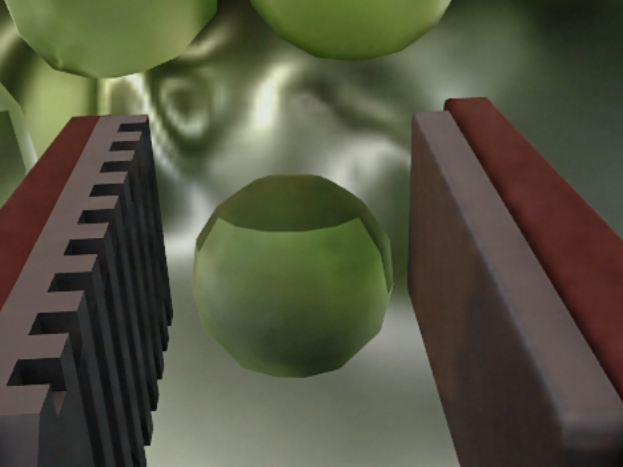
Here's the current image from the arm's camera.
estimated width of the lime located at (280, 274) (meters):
0.020
